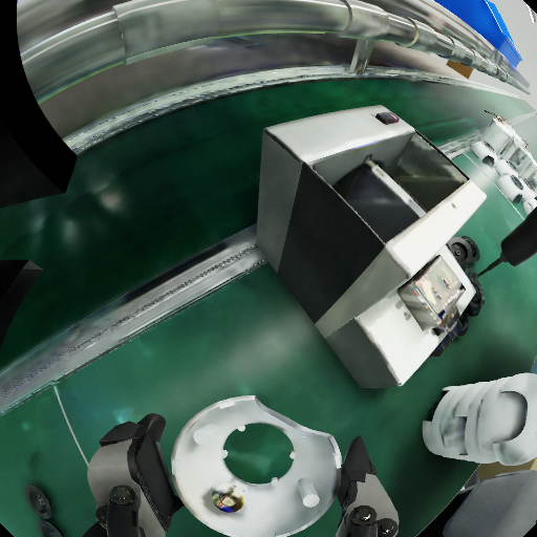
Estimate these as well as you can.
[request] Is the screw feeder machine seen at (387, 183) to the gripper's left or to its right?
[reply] I'd say right.
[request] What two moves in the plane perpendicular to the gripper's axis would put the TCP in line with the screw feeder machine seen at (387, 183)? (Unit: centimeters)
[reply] The sideways and vertical offset from the gripper's axis to the screw feeder machine seen at (387, 183) is 8.3 cm to the right and 14.0 cm up.
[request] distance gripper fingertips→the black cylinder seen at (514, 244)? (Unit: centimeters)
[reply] Around 23.1 cm to the black cylinder seen at (514, 244).
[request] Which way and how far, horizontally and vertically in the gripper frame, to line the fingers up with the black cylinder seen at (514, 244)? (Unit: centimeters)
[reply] The alignment correction needed for the black cylinder seen at (514, 244) in the gripper's frame is 20.2 cm to the right and 10.5 cm up.
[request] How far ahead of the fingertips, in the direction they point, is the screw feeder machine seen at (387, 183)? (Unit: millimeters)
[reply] Around 54 mm to go.
